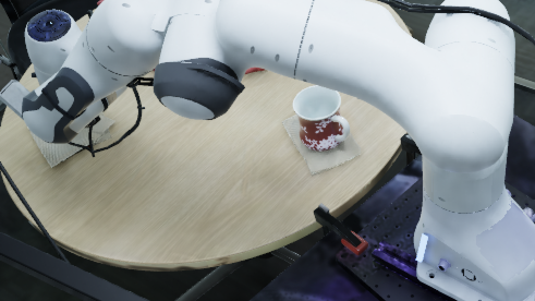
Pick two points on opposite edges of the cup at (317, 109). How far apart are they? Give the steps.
Real size ~ 12.8 cm
Edge pixels: (310, 86), (330, 149)
Apparent size = sqrt((330 - 310)**2 + (149 - 86)**2) = 66 px
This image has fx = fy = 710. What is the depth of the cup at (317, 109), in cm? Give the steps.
Depth = focal length * real size / apparent size = 710 * 12.8 / 66 = 137.7 cm
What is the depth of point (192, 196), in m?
1.348
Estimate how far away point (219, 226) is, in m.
1.294
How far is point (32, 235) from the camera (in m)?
2.240
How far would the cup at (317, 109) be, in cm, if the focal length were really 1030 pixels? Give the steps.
Depth = focal length * real size / apparent size = 1030 * 12.8 / 66 = 199.8 cm
